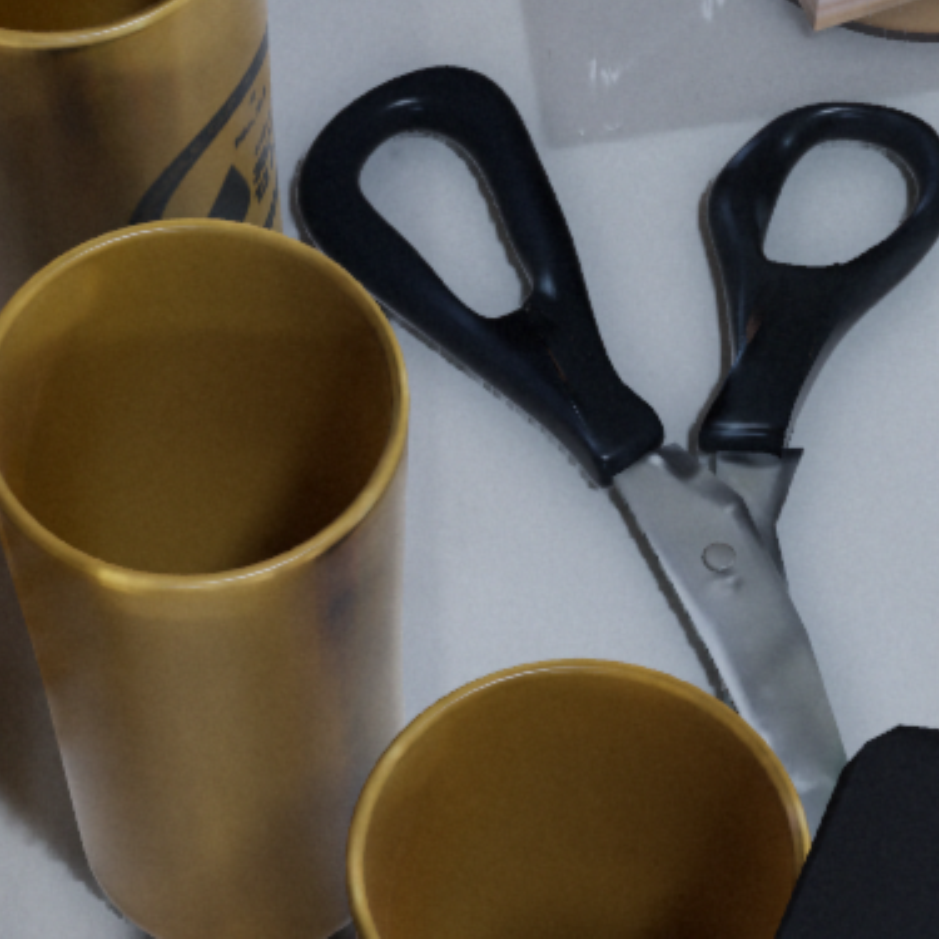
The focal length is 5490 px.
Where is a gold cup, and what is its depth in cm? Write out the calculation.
Pixel: (231, 599)
Edges: (12, 578), (402, 578)
Size in the image = 402 - 12 = 390 px
Actual size ~ 6.0 cm
Depth = focal length * actual size / size in the image = 5490 * 6.0 / 390 = 84.5 cm
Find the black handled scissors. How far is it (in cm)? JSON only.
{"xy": [724, 549], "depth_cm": 94.8}
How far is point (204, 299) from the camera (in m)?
0.848
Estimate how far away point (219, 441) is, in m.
0.880
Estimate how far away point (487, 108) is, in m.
0.995
